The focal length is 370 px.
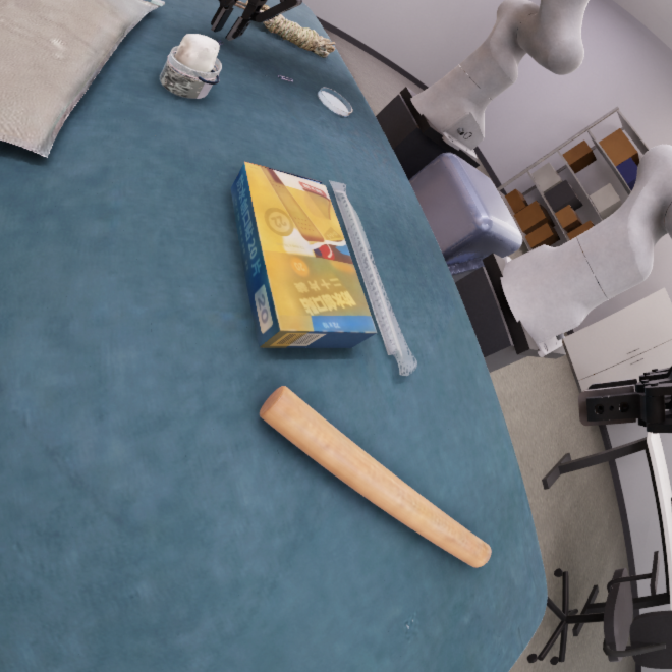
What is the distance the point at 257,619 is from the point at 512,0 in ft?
3.42

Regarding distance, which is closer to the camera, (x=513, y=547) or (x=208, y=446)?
(x=208, y=446)

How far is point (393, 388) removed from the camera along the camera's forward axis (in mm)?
316

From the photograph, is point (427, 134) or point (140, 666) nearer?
point (140, 666)

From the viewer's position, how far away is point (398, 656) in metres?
0.20

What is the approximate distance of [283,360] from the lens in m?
0.26

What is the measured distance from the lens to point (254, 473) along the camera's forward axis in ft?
0.69

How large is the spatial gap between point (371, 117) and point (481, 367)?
1.448ft

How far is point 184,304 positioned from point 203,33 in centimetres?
43.2

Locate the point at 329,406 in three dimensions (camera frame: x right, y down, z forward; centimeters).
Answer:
(-0.5, 5.1, 26.7)

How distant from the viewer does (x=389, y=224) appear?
0.43 metres

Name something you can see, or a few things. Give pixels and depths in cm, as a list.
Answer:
- wooden stick (340, 459): 22.6 cm
- round tub (176, 71): 27.4 cm
- plastic wrapped tube (380, 310): 33.2 cm

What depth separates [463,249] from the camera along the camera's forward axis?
2.210 feet

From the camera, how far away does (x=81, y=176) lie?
207 mm

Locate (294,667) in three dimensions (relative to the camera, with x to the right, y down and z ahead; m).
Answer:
(-0.026, 0.202, 0.164)

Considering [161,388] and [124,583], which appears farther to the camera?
[161,388]

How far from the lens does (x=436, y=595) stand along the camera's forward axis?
9.81 inches

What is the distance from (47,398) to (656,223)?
0.69 metres
